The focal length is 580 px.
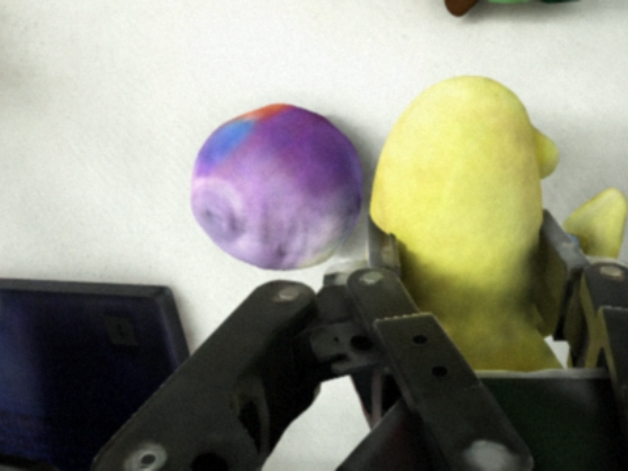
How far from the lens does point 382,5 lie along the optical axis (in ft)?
0.735

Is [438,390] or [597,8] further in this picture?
[597,8]

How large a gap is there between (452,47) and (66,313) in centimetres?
25.7

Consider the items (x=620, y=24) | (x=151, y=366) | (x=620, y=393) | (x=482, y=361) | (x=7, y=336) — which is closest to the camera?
(x=620, y=393)

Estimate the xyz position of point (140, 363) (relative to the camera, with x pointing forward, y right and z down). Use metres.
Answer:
(0.338, -0.098, 0.072)

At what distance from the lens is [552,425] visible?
0.088 meters

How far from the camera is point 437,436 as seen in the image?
0.080 metres

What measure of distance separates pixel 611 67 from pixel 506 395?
0.157 m

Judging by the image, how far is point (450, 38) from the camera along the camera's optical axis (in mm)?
219

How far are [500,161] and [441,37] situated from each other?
3.85 inches

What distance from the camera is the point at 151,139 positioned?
291 millimetres

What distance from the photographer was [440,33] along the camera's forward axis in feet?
0.722

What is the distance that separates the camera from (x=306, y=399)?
0.126 meters

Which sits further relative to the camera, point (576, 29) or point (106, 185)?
point (106, 185)

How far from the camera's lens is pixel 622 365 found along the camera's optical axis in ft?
0.298

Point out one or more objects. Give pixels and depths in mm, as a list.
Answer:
- purple plush fruit (270, 177): 204 mm

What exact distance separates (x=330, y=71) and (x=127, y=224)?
14.6 centimetres

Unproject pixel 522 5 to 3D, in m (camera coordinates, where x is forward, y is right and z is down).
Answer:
(0.205, 0.075, -0.083)
